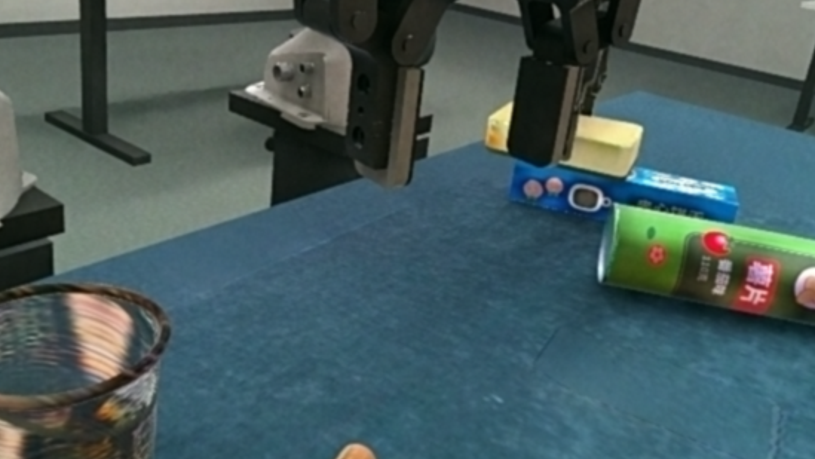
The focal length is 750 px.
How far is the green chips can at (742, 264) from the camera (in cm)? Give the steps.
True span: about 6.5 cm
Opposite edges: (734, 308), (749, 228)
Span in pixels = sqrt((749 - 734)^2 + (308 - 228)^2) = 81 px
Depth = focal length * true span / span in pixels = 750 * 6.5 / 81 = 60.2 cm
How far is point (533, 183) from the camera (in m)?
0.790
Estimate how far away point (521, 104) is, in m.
0.277
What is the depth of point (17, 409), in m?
0.280
